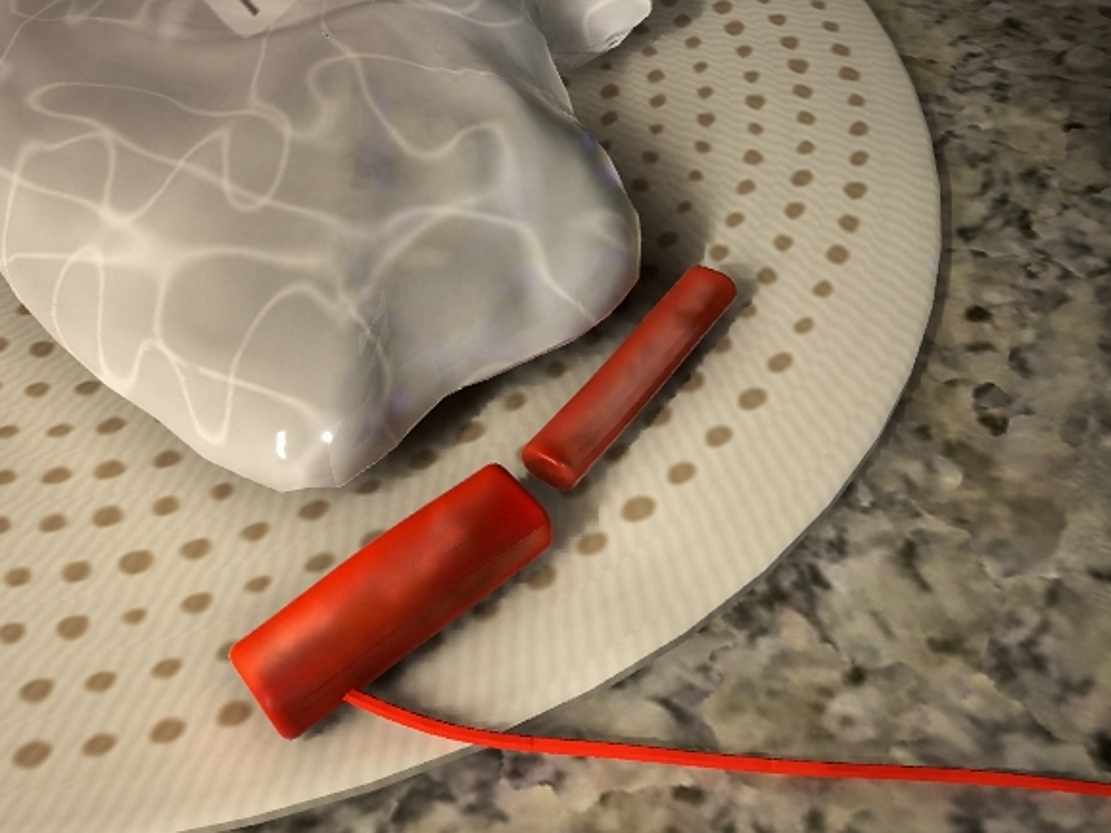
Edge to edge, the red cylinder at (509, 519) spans two centimetres.
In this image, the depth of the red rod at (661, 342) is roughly twenty-three centimetres.
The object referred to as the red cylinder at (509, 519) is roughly six centimetres long.
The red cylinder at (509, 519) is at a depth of twenty centimetres.
